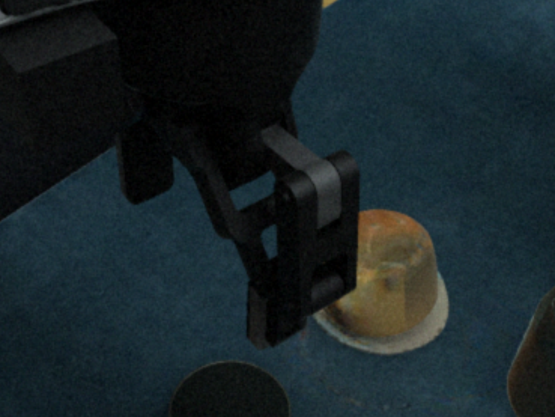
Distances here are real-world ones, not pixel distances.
Between the point at (101, 115) and the point at (6, 73), how far is it?
Answer:
~0.026 meters
Estimate depth: the point at (283, 91).
Answer:
~0.297 meters
Checking: how far is the point at (283, 91) from the point at (115, 17)?
Answer:
~0.054 meters
What depth would a depth sensor at the camera report for the point at (176, 130)?
Answer:
~0.316 meters
From where this photo was taken, how far away is the point at (337, 228)?
Answer:
~0.303 meters
Depth reading at the point at (115, 17)?
Answer:
~0.275 meters
